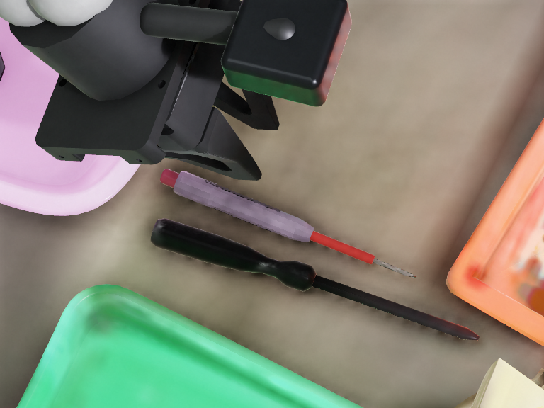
The distance from the camera to the black handled screwdriver at (222, 250) is 1028 millimetres.
As the crow flies, the surface at (496, 84) to the black handled screwdriver at (222, 250) is 165 millimetres.
The camera is separated from the surface at (136, 310) by 1014 millimetres.
The surface at (436, 377) is at a depth of 1028 millimetres.
In the real scene, the surface at (506, 59) and the surface at (436, 377) are separated by 167 millimetres, point to point.
Going straight from the surface at (270, 100) to the surface at (123, 202) covers 113 millimetres.
The distance from the camera to the surface at (270, 100) is 976 millimetres.
The real-world distance between the surface at (136, 310) and the surface at (173, 181) is approximately 70 millimetres.
